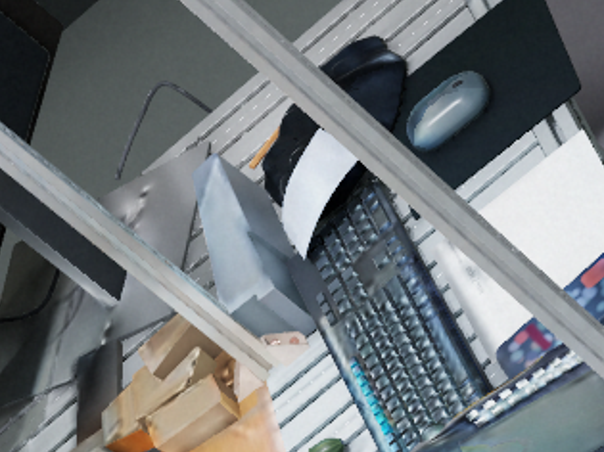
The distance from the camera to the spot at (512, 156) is 4.4 m.
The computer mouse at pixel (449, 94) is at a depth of 4.5 m.
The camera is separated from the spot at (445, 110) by 4.5 m.
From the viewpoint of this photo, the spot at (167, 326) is 4.6 m away.
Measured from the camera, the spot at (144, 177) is 4.8 m away.
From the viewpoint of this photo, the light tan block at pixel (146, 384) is 4.6 m away.
